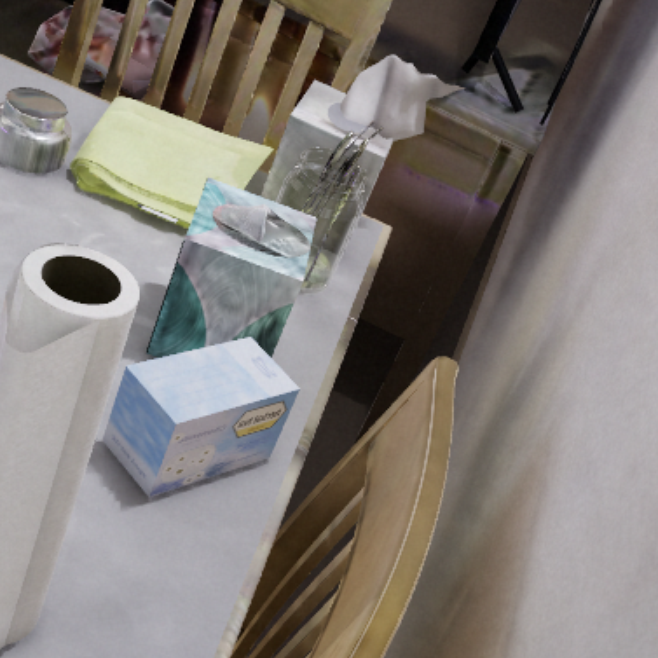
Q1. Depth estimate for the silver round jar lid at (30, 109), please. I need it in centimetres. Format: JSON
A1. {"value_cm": 123.1}

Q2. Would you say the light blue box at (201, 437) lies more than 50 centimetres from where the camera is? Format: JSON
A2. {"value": true}

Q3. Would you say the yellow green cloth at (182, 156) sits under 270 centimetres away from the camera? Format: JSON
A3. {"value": true}

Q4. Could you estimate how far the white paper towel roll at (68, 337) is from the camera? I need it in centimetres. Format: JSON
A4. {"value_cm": 62.6}

